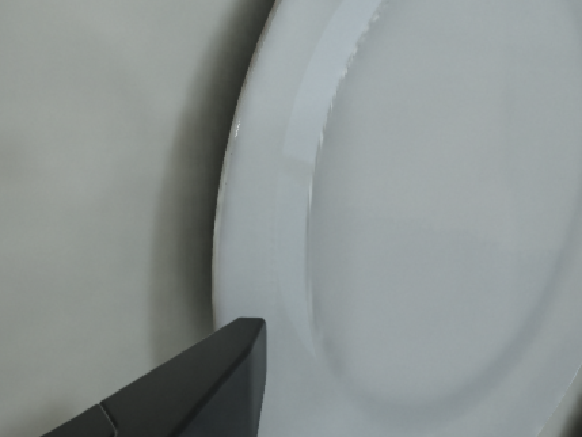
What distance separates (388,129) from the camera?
0.534 feet

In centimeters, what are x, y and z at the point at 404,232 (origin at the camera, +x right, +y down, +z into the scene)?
(2.8, 0.3, 17.6)

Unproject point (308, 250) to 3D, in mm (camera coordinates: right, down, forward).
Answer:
(4, 7, 154)

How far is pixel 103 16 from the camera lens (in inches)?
4.52

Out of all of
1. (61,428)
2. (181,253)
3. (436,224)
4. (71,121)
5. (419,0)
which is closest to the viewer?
(61,428)

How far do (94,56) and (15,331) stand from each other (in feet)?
0.15

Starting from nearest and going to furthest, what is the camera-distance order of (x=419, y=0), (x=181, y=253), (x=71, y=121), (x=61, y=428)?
(x=61, y=428) < (x=71, y=121) < (x=181, y=253) < (x=419, y=0)

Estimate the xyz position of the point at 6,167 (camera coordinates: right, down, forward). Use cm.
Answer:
(-4.2, -0.8, 11.2)

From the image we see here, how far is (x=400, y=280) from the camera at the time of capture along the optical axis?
180 millimetres

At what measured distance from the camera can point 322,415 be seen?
16.3 centimetres

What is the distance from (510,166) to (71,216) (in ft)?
0.42

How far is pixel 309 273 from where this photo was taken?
0.16 metres

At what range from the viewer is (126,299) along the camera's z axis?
13.2 cm

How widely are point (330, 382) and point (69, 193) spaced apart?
0.07 metres

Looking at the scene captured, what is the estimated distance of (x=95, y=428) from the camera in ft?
0.24

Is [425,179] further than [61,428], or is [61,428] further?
[425,179]

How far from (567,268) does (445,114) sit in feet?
0.31

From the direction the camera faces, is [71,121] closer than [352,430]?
Yes

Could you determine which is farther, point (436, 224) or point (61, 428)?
point (436, 224)

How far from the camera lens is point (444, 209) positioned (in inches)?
7.29

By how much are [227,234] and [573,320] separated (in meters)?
0.16

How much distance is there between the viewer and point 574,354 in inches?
9.63

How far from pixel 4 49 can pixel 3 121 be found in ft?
0.03
